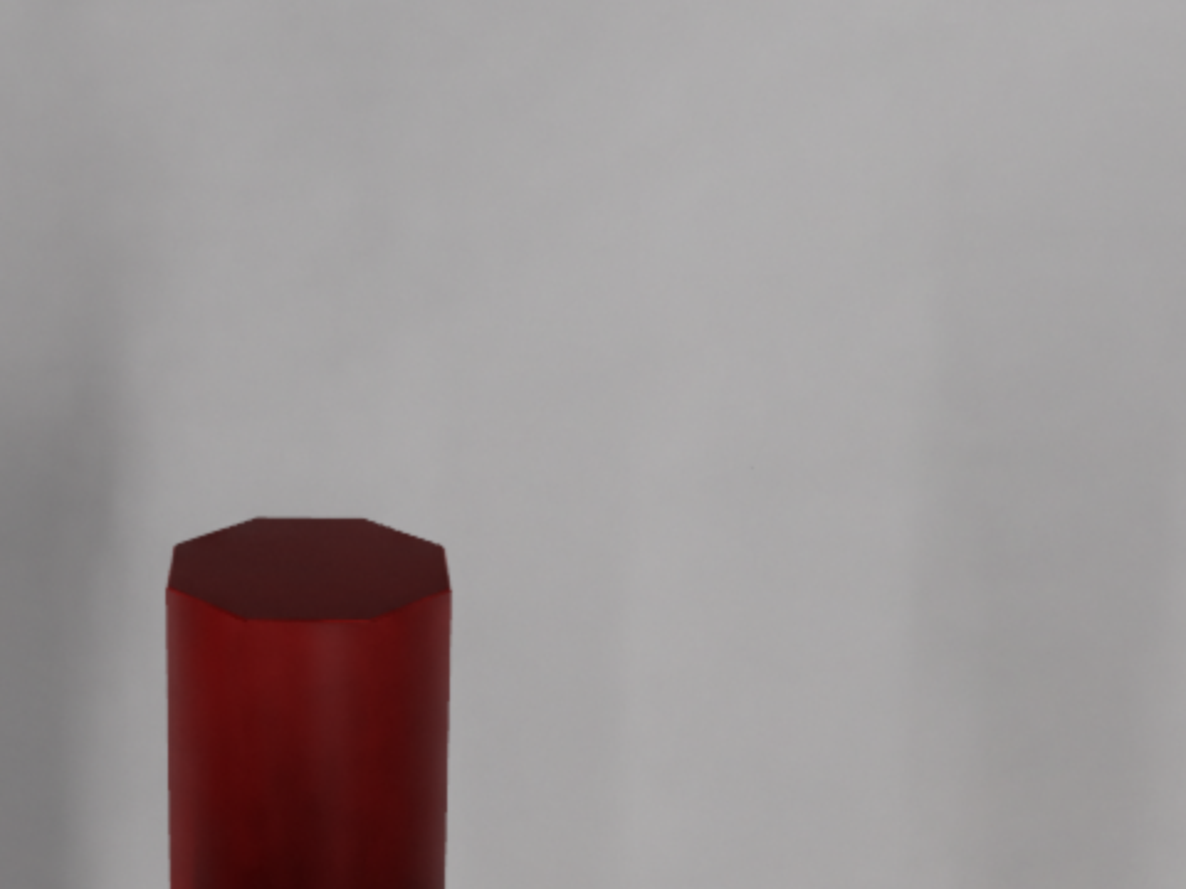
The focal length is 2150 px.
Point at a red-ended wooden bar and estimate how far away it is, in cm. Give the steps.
Pixel: (302, 677)
Edge pixels: (171, 882), (444, 882)
Size in the image = 444 − 171 = 273 px
Actual size ≈ 2.2 cm
Depth = focal length × actual size ÷ size in the image = 2150 × 2.2 ÷ 273 = 17.3 cm
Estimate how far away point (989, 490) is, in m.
0.27
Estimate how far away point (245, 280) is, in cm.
25.7
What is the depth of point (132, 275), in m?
0.26
